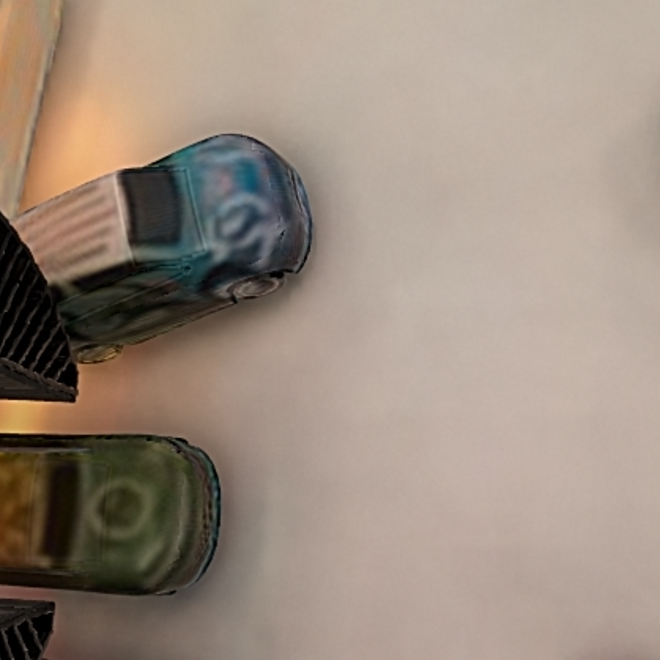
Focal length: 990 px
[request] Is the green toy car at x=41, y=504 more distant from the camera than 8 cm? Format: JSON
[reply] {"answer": true}
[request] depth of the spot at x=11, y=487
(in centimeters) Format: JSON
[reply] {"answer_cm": 19.1}
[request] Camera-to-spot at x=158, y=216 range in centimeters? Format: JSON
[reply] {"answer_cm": 19.3}
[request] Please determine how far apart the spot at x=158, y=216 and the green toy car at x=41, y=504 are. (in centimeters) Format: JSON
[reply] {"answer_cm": 5.8}
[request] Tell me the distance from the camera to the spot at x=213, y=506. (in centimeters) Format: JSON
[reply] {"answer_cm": 19.4}
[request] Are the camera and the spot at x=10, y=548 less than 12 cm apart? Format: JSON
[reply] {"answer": false}
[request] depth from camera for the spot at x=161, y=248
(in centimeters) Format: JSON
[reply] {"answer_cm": 19.0}
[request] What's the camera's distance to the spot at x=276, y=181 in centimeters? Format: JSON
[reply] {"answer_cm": 19.4}
